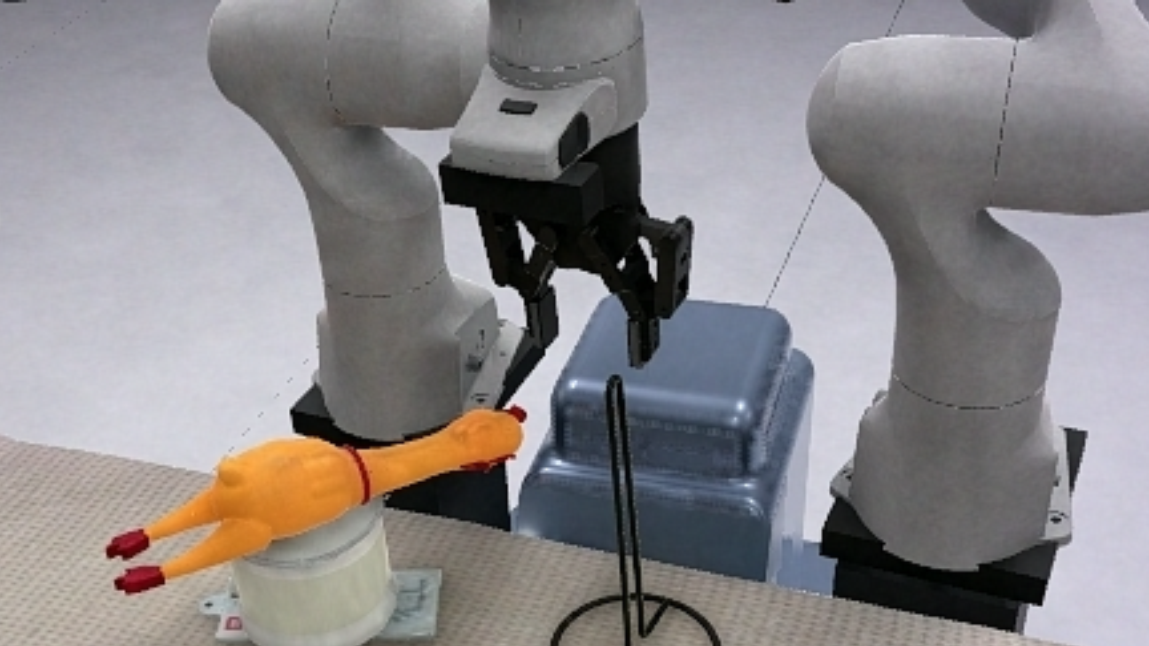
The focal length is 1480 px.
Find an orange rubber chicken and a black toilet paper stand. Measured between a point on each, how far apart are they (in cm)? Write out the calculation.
Orange rubber chicken: at (291, 477), depth ≈ 106.1 cm
Black toilet paper stand: at (714, 636), depth ≈ 112.1 cm
Offset across the image ≈ 33.6 cm
Depth offset = 112.1 - 106.1 = 6.0 cm
Straight-line distance = √(offset across the image² + depth offset²) = √(33.6² + 6.0²) = 34.1 cm
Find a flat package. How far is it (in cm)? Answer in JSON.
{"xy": [413, 602], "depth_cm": 118.0}
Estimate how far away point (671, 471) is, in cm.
136.1
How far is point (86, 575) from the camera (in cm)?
125.5
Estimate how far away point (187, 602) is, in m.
1.216
